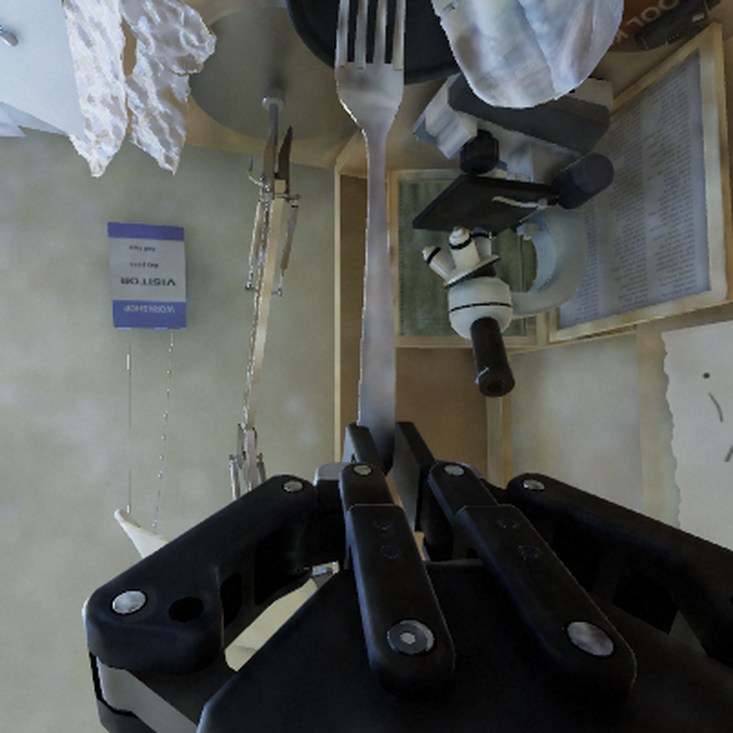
To center on the microscope at x=550, y=193, the arm must translate right.
To grasp the desk lamp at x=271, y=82, the jaws have to slide left.
The camera sees the desk lamp at a depth of 16.9 inches.
For pointing at the desk lamp, the required shift in the wrist image is up.
